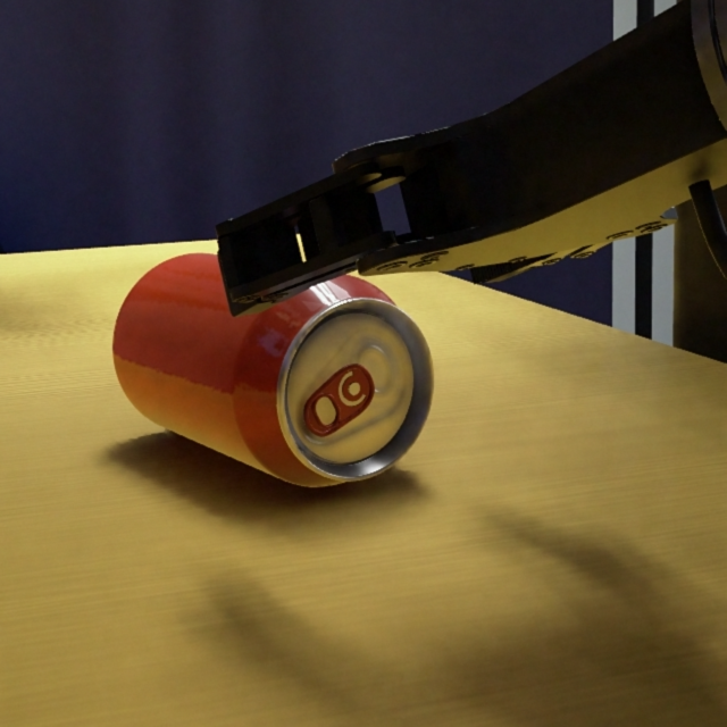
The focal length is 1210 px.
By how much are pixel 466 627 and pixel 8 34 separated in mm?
1299

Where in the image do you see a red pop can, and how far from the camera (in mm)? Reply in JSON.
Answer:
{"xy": [294, 393], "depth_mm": 344}

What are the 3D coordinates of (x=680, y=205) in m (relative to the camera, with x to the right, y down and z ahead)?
(0.154, -0.077, 0.586)

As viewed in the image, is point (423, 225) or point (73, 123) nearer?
point (423, 225)

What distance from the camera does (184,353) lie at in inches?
14.71

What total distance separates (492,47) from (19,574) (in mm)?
1406

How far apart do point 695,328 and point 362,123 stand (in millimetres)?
1036

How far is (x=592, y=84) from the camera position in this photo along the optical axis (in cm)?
22.3

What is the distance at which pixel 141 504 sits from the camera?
1.172ft

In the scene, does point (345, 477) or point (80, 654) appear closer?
point (80, 654)

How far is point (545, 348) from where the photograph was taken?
0.568m

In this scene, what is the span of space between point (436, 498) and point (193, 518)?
71 mm

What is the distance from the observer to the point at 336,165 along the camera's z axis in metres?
0.255

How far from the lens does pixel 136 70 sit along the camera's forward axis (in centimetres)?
145.6

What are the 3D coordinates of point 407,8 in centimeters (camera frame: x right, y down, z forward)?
(5.7, -46.0, 156.4)

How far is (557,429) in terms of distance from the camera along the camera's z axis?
1.385ft

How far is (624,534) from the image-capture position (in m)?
0.316

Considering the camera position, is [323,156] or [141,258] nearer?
[141,258]
